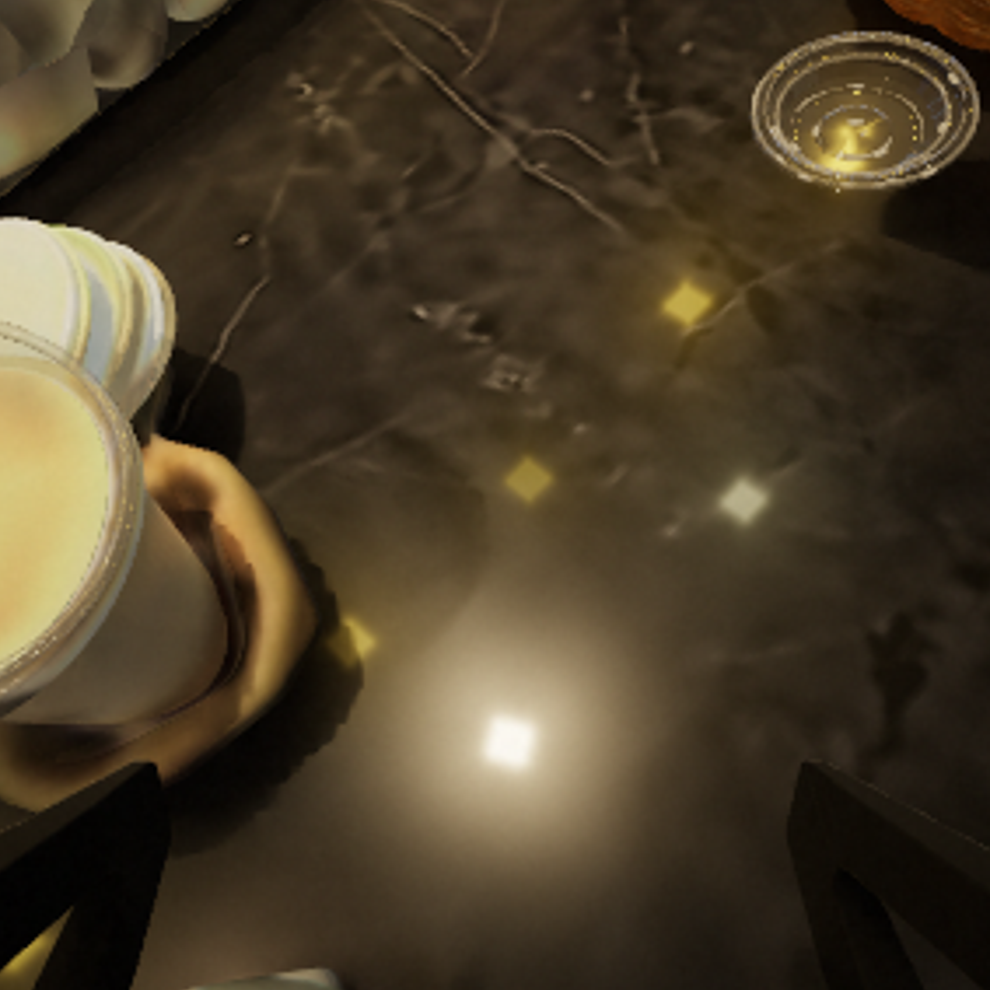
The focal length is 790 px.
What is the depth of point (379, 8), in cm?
40.0
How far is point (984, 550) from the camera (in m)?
0.258
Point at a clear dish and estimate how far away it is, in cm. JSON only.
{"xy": [883, 96], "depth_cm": 33.1}
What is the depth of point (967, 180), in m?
0.312
